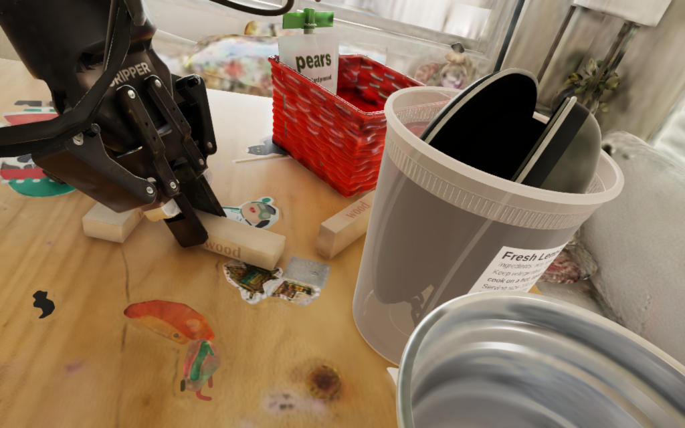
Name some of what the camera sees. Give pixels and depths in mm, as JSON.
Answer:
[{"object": "plush toy", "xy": [449, 75], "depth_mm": 1623}, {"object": "wooden block", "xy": [253, 251], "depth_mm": 293}]

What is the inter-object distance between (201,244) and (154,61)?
0.122 metres

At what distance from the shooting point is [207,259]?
11.69 inches

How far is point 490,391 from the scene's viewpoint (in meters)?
0.156

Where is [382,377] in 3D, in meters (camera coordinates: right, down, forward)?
(0.023, 0.094, 0.251)

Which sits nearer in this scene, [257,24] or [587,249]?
[587,249]

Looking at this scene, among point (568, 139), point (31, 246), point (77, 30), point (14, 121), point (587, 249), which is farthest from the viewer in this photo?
point (587, 249)

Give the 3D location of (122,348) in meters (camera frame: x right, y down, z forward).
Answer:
(-0.116, 0.071, 0.231)

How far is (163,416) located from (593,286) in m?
1.378

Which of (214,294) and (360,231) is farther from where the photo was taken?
(360,231)

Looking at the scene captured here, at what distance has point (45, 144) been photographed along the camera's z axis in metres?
0.139

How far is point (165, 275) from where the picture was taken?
277mm

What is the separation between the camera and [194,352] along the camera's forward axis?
0.237m

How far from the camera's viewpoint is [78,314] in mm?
241

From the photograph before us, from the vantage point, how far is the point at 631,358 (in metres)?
0.136

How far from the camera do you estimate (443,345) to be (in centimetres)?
13.5

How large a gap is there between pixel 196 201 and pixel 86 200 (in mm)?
84

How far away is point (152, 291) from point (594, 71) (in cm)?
199.1
